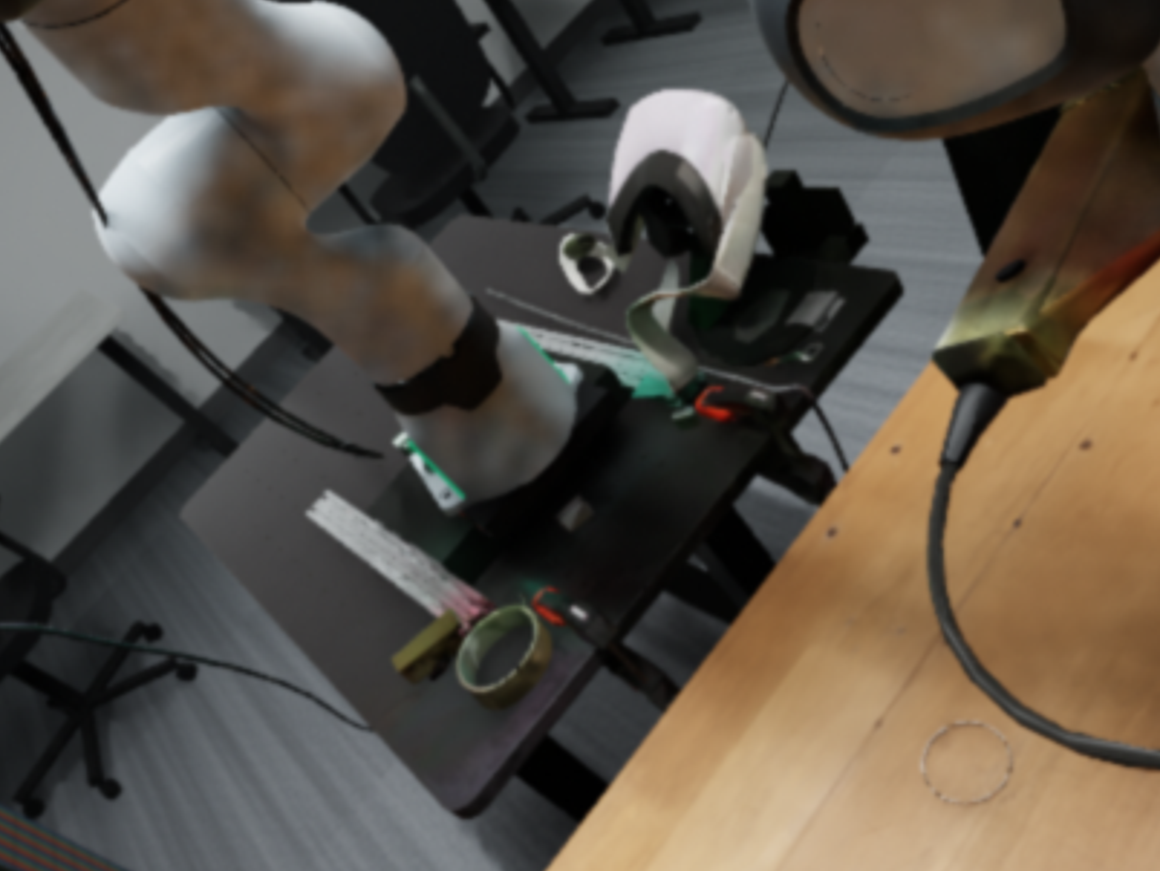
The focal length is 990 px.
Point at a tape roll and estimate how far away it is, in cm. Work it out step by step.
Position in the image: (529, 679)
Opposite edges: (470, 692), (539, 623)
Span in the image = √((539 − 470)² + (692 − 623)²) = 98 px
Real span ≈ 7.9 cm
Distance from the camera = focal length × real span / span in the image = 990 × 7.9 / 98 = 79.8 cm
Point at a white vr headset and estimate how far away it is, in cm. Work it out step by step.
Position in the image: (722, 209)
Opposite edges: (664, 377), (700, 92)
Span in the image = √((700 − 664)² + (377 − 92)²) = 287 px
Real span ≈ 24.3 cm
Distance from the camera = focal length × real span / span in the image = 990 × 24.3 / 287 = 83.8 cm
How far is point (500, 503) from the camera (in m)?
0.885
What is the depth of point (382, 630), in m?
0.973
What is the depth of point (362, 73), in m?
0.696
